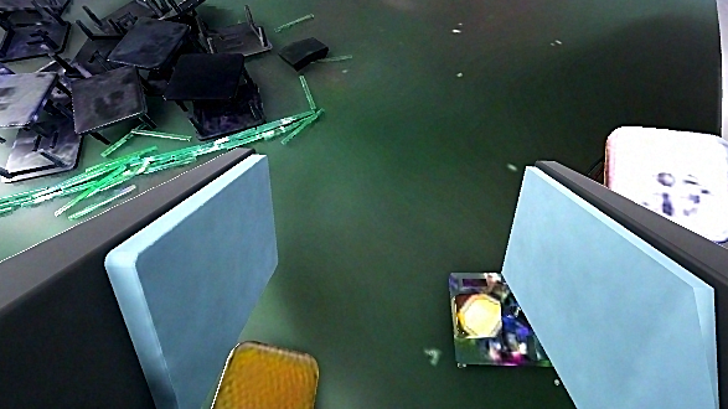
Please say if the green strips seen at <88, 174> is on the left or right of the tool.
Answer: Left
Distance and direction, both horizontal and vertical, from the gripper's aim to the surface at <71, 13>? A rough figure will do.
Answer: Left: 0.27 m and up: 0.07 m
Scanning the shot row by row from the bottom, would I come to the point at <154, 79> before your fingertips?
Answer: No
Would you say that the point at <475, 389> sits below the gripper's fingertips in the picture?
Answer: Yes
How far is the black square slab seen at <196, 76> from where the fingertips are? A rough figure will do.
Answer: About 0.19 m
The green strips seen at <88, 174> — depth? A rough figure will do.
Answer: About 0.18 m
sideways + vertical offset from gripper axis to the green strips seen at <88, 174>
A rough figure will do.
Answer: Left: 0.18 m and down: 0.03 m
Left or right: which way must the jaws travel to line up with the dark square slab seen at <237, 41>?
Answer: Left
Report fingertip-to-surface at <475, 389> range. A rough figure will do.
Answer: About 0.11 m
